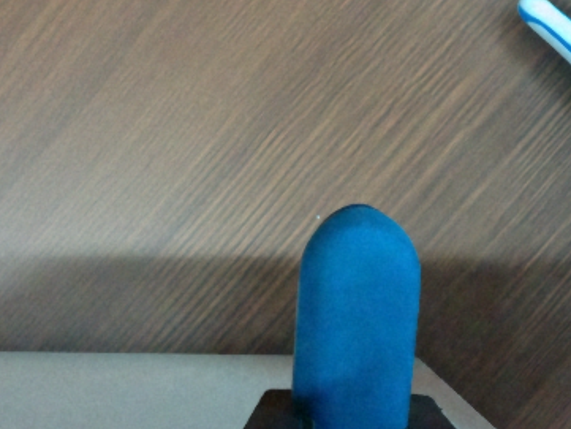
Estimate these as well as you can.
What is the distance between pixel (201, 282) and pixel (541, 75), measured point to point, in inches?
around 5 inches
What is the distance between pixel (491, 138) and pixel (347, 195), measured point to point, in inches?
around 2 inches
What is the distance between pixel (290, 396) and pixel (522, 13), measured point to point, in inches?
around 10 inches
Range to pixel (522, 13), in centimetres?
around 32 centimetres
